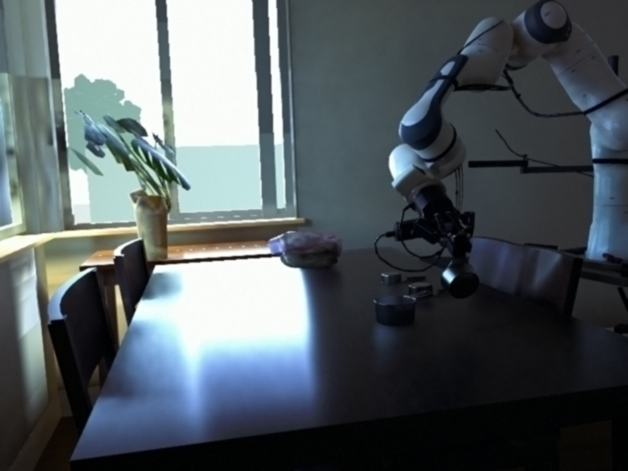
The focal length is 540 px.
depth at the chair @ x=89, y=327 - 3.7ft
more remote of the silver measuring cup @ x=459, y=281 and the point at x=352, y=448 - The silver measuring cup @ x=459, y=281
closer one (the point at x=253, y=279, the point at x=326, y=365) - The point at x=326, y=365
